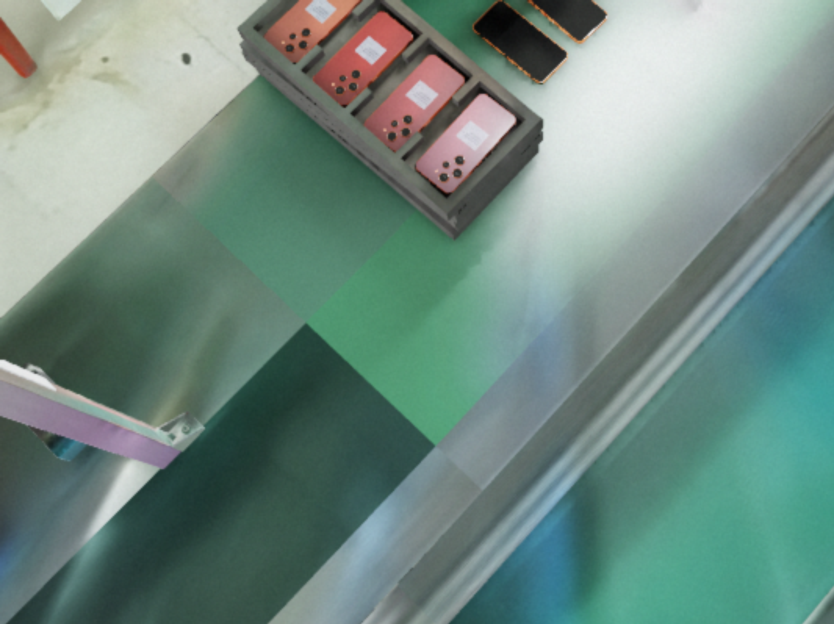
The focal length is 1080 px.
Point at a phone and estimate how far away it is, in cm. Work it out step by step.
Position in the image: (540, 68)
Edge pixels: (485, 13), (555, 70)
Span in pixels = √((555 − 485)² + (70 − 13)²) = 90 px
Actual span ≈ 16.9 cm
Depth = focal length × actual span ÷ span in pixels = 1080 × 16.9 ÷ 90 = 202.8 cm
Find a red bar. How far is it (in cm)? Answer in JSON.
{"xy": [27, 66], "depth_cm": 275.0}
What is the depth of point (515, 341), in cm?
179.9
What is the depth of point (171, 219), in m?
1.878
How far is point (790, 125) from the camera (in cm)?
187.4
